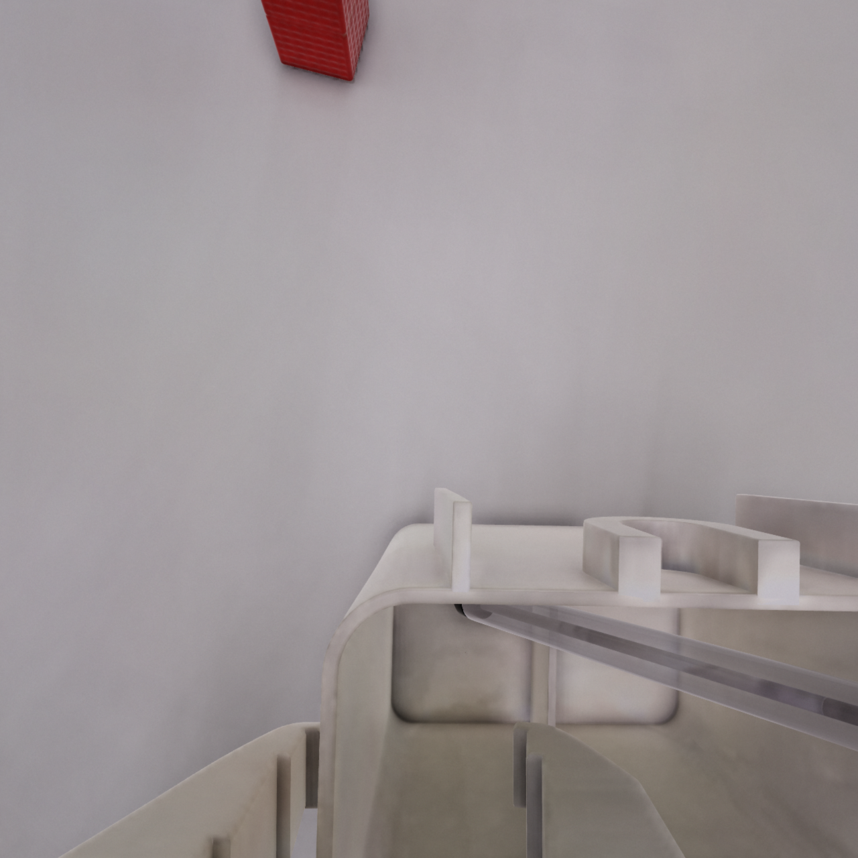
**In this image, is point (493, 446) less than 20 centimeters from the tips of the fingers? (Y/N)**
Y

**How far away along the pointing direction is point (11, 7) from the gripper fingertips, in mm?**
69

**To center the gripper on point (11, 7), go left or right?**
left

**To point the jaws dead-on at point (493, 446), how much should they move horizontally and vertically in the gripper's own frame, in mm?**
right 19; up 46

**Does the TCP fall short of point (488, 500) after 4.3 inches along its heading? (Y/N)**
N

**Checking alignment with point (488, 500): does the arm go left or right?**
right

